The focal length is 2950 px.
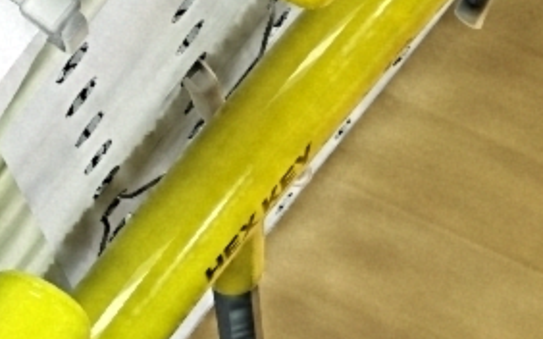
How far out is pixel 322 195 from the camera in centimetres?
78.7

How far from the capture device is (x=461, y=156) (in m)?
0.79

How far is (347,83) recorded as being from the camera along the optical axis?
511 millimetres

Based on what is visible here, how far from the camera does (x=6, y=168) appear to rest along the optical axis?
1.373 ft

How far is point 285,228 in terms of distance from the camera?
2.576 feet

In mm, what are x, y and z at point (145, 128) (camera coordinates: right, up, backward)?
(-22, 7, -513)

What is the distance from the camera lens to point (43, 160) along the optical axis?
445 mm

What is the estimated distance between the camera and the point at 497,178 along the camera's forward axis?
2.584 feet

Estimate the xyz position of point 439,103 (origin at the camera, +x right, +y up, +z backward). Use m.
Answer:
(0.045, 0.018, -0.791)

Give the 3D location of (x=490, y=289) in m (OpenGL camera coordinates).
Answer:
(0.058, -0.032, -0.782)

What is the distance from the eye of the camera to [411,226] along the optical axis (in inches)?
30.92

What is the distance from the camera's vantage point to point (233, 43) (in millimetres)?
538
